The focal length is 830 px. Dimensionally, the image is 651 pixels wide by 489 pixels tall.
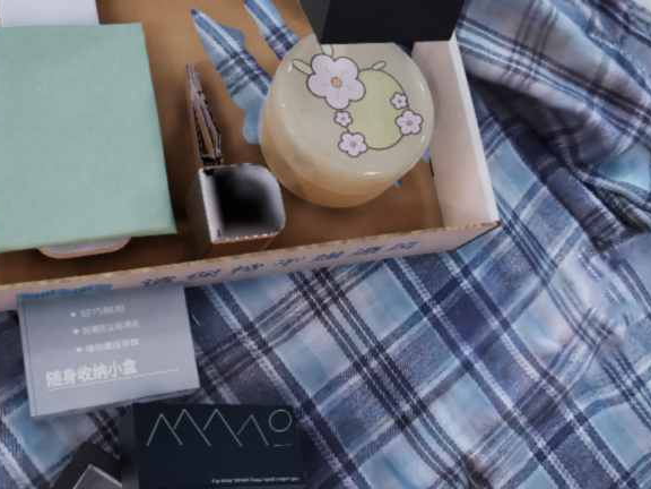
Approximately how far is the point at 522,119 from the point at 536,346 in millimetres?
119

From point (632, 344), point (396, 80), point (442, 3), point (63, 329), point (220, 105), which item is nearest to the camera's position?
point (442, 3)

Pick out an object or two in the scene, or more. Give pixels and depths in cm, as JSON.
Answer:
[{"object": "green rectangular slab", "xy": [67, 189], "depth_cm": 33.9}, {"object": "small gray box", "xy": [110, 333], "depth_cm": 33.3}, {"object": "silver nail clipper", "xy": [193, 84], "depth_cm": 38.0}, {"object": "round tin", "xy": [266, 138], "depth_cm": 37.7}, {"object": "small silver black block", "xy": [224, 229], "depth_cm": 33.2}]

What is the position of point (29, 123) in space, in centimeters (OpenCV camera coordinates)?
(-12.1, -4.9, 34.2)

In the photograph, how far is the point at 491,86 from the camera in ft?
1.404

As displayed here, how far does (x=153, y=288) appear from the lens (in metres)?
0.343

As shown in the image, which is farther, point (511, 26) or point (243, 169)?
point (511, 26)

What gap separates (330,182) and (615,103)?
0.164 m

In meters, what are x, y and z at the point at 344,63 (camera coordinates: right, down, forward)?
(0.008, -0.079, 0.366)

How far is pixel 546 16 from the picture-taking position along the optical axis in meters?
0.409

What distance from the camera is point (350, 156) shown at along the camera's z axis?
13.96 inches

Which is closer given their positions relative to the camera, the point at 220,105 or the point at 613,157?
the point at 220,105

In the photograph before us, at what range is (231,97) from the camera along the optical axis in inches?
15.69

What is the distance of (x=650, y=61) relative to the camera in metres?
0.467

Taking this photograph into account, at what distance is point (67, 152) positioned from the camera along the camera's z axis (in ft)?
1.124

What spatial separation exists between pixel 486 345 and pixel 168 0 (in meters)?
0.226

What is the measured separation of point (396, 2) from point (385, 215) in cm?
17.6

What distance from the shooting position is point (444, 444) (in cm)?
38.0
